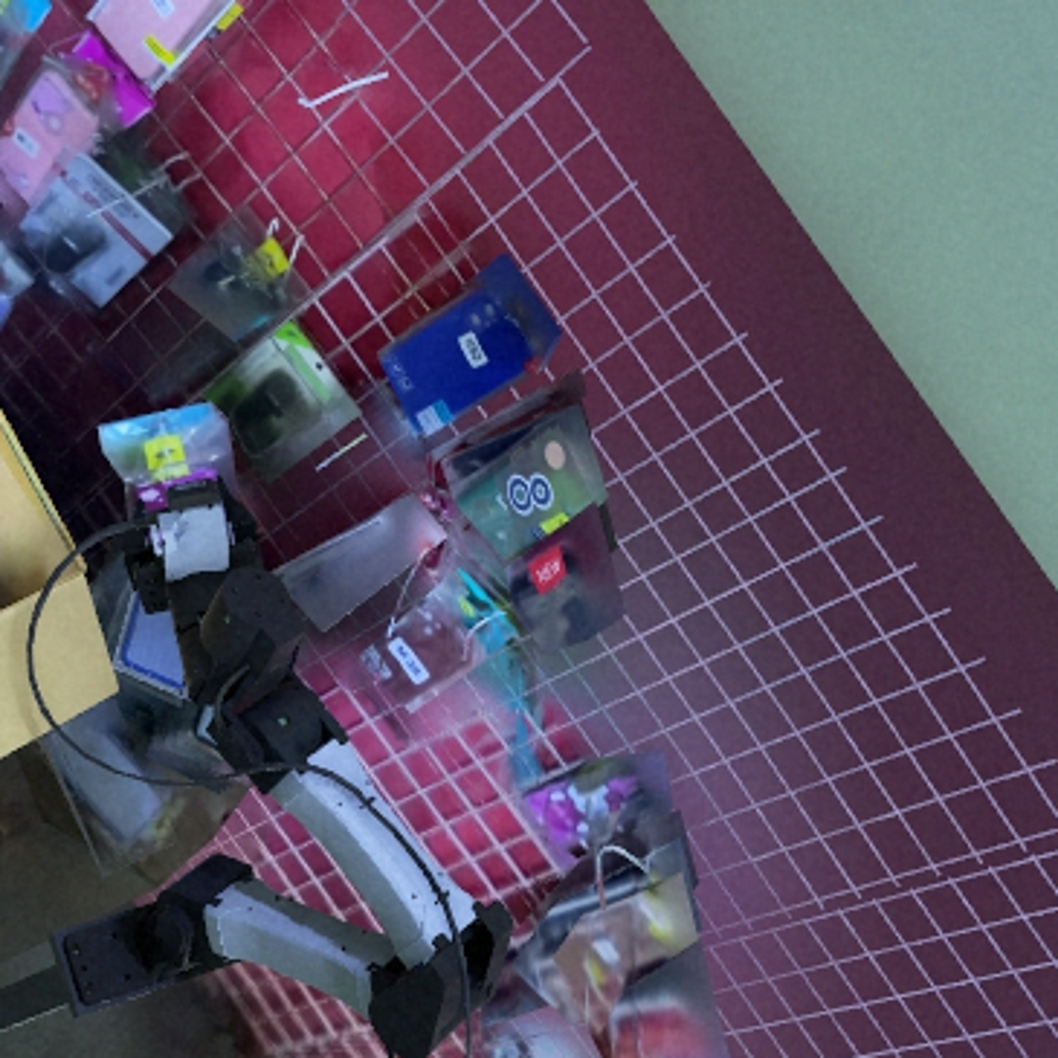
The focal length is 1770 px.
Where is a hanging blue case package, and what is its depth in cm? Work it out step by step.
Position in the image: (488, 314)
Endpoints: (436, 304), (497, 396)
Apparent size = sqrt((497 - 436)^2 + (396 - 304)^2) = 110 px
True size ≈ 9.7 cm
Distance = focal length * true size / apparent size = 1770 * 9.7 / 110 = 156.1 cm
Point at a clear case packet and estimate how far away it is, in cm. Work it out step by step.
Position in the image: (439, 662)
Endpoints: (408, 611), (463, 675)
Apparent size = sqrt((463 - 408)^2 + (675 - 611)^2) = 84 px
True size ≈ 8.4 cm
Distance = focal length * true size / apparent size = 1770 * 8.4 / 84 = 177.0 cm
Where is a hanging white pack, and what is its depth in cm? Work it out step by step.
Position in the image: (82, 250)
Endpoints: (51, 183), (138, 270)
Apparent size = sqrt((138 - 51)^2 + (270 - 183)^2) = 123 px
True size ≈ 12.2 cm
Distance = focal length * true size / apparent size = 1770 * 12.2 / 123 = 175.6 cm
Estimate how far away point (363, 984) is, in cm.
144.0
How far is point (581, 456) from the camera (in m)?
1.53
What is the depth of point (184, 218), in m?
1.79
